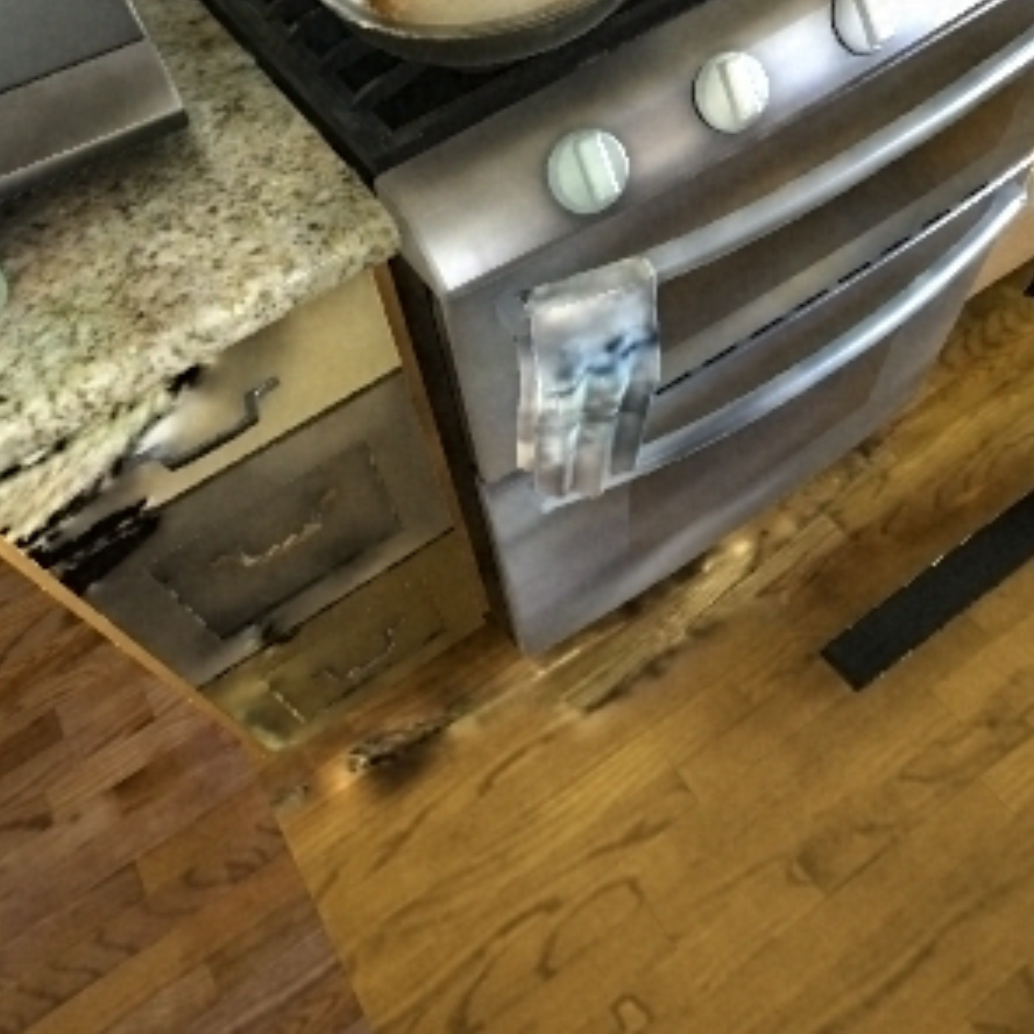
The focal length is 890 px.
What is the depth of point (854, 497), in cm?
144.0
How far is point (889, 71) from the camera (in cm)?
72.5
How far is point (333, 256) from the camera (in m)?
0.620
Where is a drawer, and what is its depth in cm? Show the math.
Pixel: (197, 609)
Edges: (119, 630), (428, 450)
Size in pixels = √((428 − 119)² + (630 − 450)²) = 358 px
Physical size ≈ 32.9 cm
Depth = focal length × physical size ÷ size in pixels = 890 × 32.9 ÷ 358 = 81.8 cm
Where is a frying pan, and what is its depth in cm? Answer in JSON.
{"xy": [539, 36], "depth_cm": 60.9}
